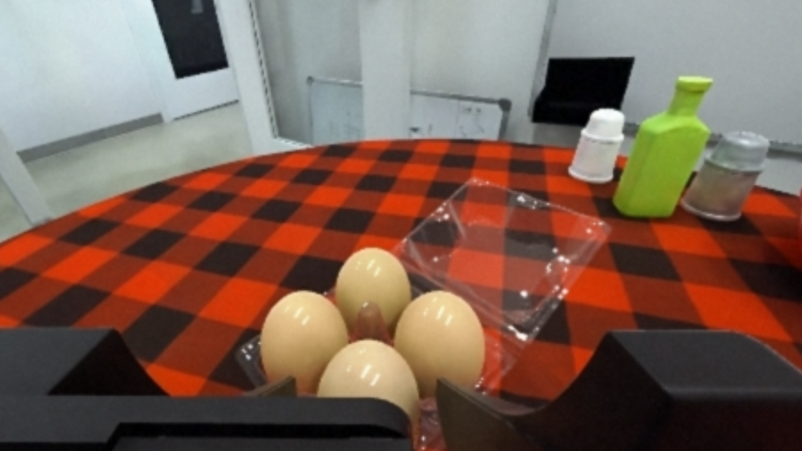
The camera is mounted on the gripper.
The translucent shaker @ x=715, y=180 sits on which side of the fingers, left or right? Tell me briefly. It's right for the translucent shaker @ x=715, y=180.
So how far away from us is the green bottle in this picture? Tell me briefly. 29.6 cm, roughly.
For alignment with the white shaker @ x=599, y=168, is a left correction of the hand required? True or false? false
how far left or right do the fingers have to go to be in line with the green bottle
Tell me briefly. About 25.5 cm right.
What's the remaining forward stroke to the white shaker @ x=599, y=168? Tell me briefly. 26.1 cm more.
